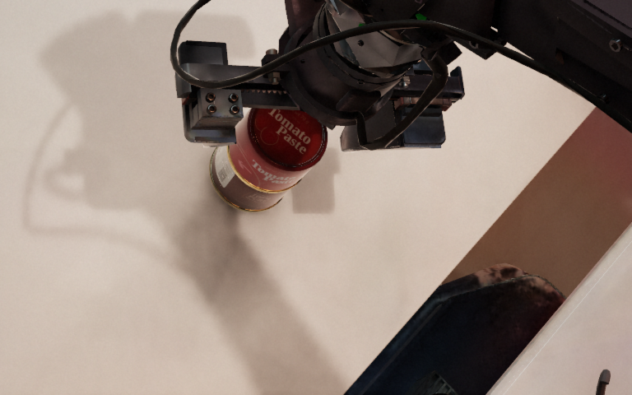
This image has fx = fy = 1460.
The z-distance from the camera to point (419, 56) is 75.2 cm.
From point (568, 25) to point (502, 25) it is 4.1 cm.
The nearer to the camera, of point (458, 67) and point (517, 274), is point (458, 67).
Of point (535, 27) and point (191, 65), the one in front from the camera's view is point (535, 27).
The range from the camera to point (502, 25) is 66.3 cm.
